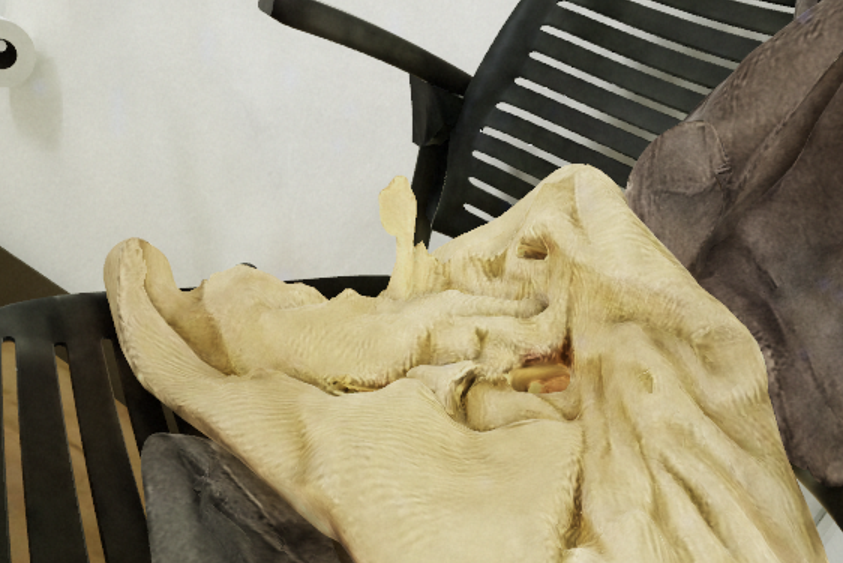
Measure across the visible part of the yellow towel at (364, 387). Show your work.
Actual span ≈ 37.0 cm
Endpoints: (144, 387), (768, 387)
Apparent span = 768 − 144 = 624 px
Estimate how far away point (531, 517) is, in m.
0.257
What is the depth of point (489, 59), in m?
0.535
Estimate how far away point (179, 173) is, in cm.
88.4
